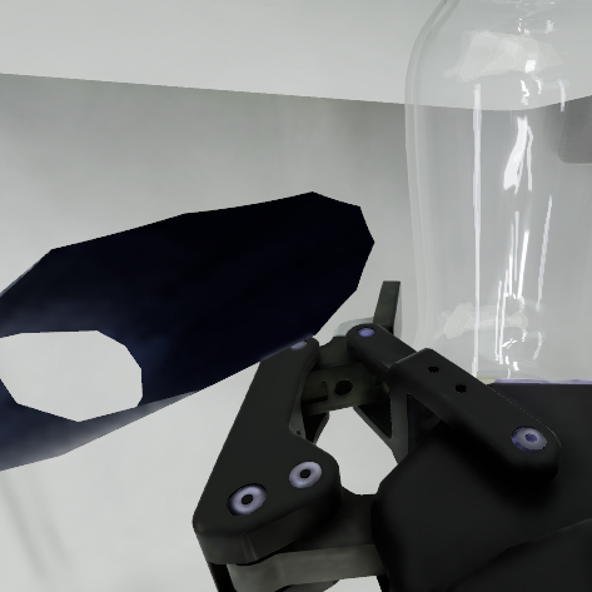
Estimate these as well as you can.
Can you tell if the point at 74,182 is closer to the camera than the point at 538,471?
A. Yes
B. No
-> B. No
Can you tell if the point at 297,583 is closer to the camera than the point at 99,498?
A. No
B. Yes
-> B. Yes
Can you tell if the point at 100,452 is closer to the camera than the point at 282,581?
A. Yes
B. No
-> B. No
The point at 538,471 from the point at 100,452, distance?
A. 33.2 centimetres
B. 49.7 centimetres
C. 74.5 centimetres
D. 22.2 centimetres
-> C. 74.5 centimetres
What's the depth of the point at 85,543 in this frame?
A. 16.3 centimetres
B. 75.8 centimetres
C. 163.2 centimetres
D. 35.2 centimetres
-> B. 75.8 centimetres
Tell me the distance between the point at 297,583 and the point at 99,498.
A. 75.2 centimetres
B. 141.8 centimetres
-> A. 75.2 centimetres
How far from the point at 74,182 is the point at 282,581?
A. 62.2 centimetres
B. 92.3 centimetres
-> A. 62.2 centimetres
